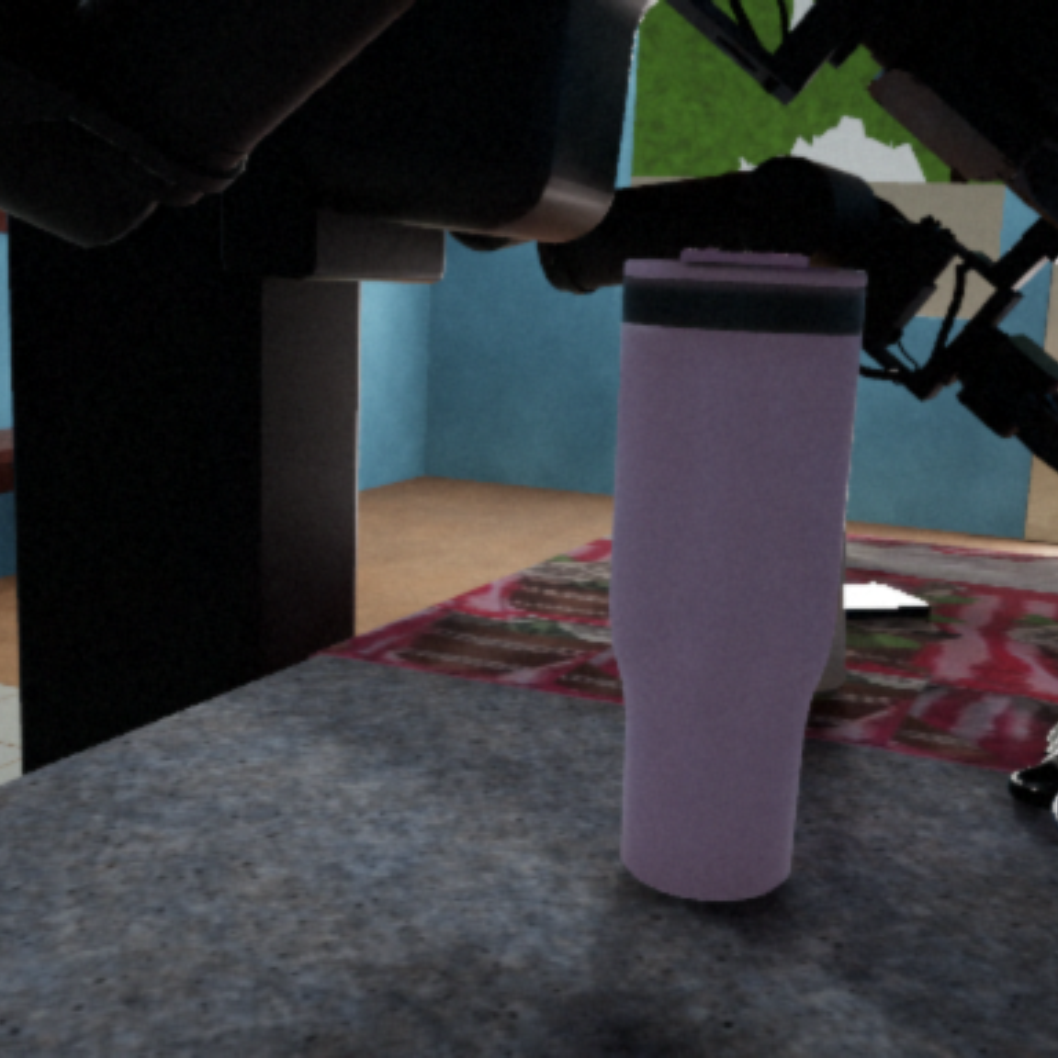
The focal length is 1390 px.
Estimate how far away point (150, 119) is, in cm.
49.0
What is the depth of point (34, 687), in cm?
90.2
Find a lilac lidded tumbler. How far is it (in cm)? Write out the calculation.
Pixel: (720, 789)
Edge pixels: (712, 900), (744, 281)
Size in pixels = √((744 - 712)² + (900 - 281)²) = 620 px
Physical size ≈ 23.0 cm
Distance = focal length × physical size / size in pixels = 1390 × 23.0 / 620 = 51.6 cm
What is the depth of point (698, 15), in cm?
40.4
